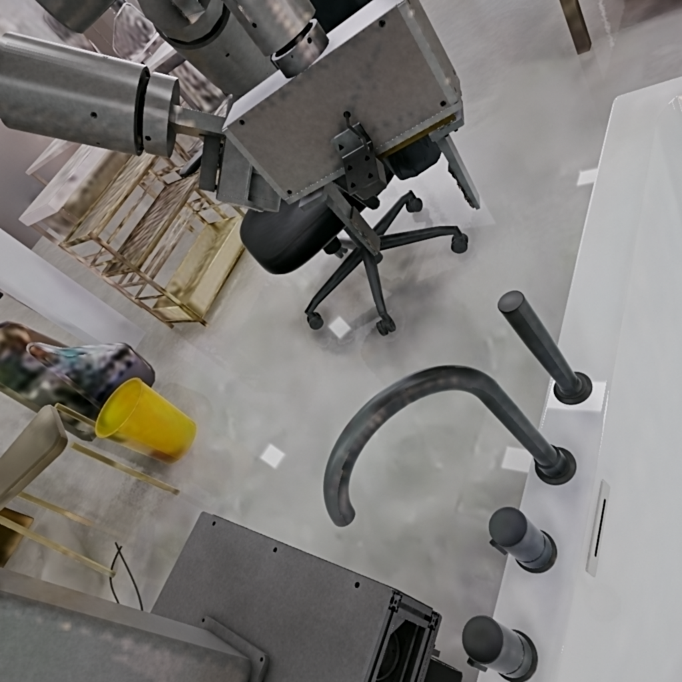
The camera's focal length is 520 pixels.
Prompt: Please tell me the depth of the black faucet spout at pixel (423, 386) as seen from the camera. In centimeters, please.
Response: Its depth is about 43.4 centimeters.

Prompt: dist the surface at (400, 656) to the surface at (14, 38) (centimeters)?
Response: Roughly 101.1 centimeters in a straight line.

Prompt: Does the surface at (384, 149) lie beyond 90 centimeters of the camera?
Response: no

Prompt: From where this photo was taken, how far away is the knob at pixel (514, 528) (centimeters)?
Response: It's roughly 50.9 centimeters from the lens.

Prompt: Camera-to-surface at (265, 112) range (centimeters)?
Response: Estimated at 39.3 centimeters.

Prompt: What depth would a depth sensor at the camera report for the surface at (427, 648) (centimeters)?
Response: It's roughly 85.7 centimeters from the lens.

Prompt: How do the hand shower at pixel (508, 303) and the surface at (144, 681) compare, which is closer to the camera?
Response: Looks like the hand shower at pixel (508, 303).

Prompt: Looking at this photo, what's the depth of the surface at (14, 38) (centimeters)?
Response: Roughly 53.5 centimeters.

